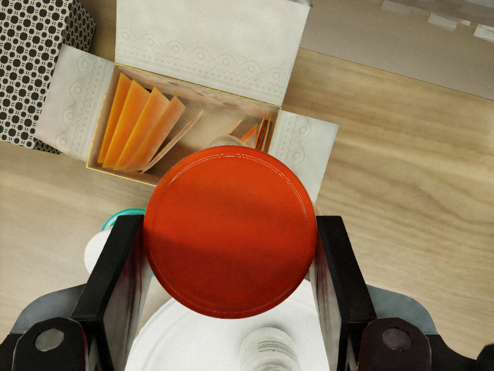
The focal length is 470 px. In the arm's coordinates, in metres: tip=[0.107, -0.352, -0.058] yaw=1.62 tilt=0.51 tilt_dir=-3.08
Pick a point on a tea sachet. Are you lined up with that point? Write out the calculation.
Tea sachet: at (150, 147)
Spot straight below the gripper: (232, 232)
Error right in the image ~ -0.064 m
Error up in the image ~ 0.036 m
Image right, in the arm's axes = (cos(yaw), sin(yaw)) = (cos(1.62), sin(1.62)) = (-0.049, 0.999)
Image up, in the arm's axes = (-sin(yaw), cos(yaw)) = (-0.999, -0.049)
Move = error right * image right + error up * image up = -0.064 * (-0.049, 0.999) + 0.036 * (-0.999, -0.049) = (-0.033, -0.066) m
Target = tip + move = (0.107, -0.352) + (-0.033, -0.066) = (0.074, -0.418) m
Length of the move = sqrt((-0.033)**2 + (-0.066)**2) = 0.074 m
Lined up (within 0.02 m)? 0.074 >= 0.02, so no
